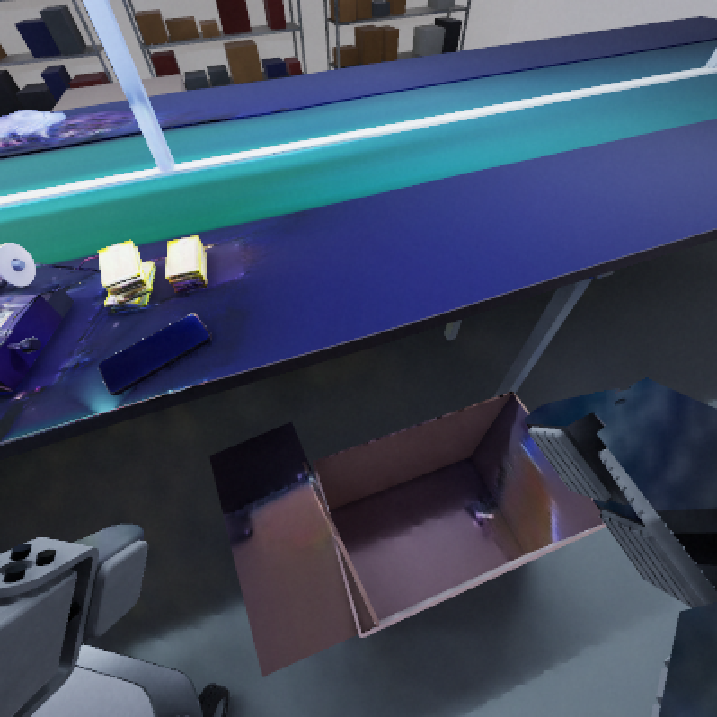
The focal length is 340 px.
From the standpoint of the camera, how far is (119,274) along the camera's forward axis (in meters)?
0.549

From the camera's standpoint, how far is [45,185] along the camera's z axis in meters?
0.871

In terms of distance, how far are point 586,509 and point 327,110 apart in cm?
142.1

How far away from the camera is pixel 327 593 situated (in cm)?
66.6

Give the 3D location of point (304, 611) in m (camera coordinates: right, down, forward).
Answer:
(-0.103, 0.428, 0.660)

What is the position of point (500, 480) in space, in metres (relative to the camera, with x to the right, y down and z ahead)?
(0.404, 0.332, 1.086)

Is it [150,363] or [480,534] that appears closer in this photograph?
[150,363]

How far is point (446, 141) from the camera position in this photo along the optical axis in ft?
3.264

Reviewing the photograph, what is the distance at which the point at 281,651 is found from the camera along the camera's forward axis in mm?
641

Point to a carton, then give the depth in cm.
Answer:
(297, 538), 70.9 cm

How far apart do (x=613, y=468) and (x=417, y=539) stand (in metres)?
1.146

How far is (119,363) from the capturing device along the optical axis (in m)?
0.522

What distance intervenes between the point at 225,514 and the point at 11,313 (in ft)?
1.734

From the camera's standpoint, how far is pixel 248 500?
2.458 ft

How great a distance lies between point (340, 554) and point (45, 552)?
67.3cm

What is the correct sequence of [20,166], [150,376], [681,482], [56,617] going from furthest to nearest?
1. [20,166]
2. [150,376]
3. [56,617]
4. [681,482]

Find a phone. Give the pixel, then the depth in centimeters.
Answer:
[121, 374], 51.2 centimeters

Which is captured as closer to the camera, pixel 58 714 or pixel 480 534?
pixel 58 714

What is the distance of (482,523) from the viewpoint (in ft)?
3.703
